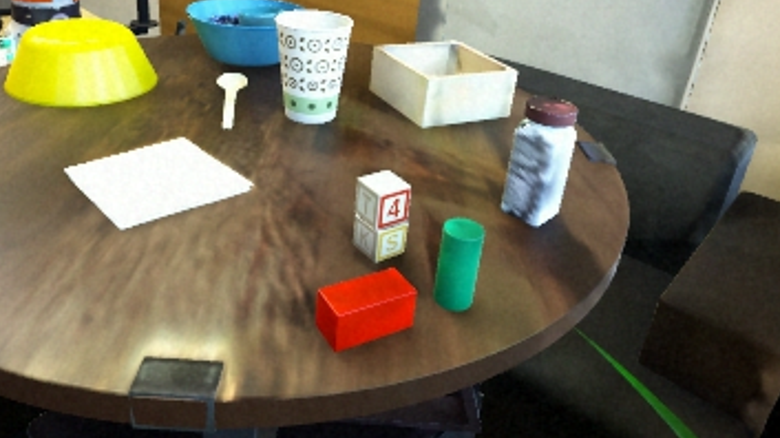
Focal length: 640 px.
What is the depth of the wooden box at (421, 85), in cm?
81.7
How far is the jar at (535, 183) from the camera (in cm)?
58.2
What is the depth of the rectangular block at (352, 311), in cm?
42.3
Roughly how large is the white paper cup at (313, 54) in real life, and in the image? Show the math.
Actual span ≈ 13.4 cm
Opposite edges: (313, 11), (313, 123)
Span in the image = 123 − 11 = 112 px
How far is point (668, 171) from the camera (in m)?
1.58
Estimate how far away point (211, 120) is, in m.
0.71
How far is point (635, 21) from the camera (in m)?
2.02
